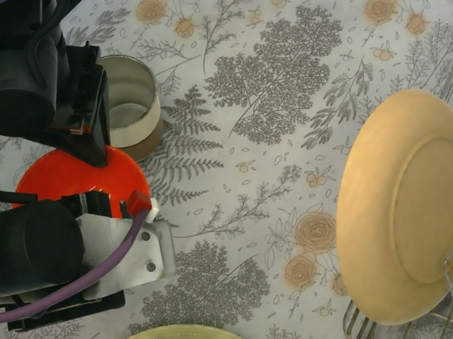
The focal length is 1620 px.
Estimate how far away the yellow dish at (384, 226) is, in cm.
133.5
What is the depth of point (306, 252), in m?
1.447
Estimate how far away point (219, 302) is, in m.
1.430
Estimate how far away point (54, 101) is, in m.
1.133
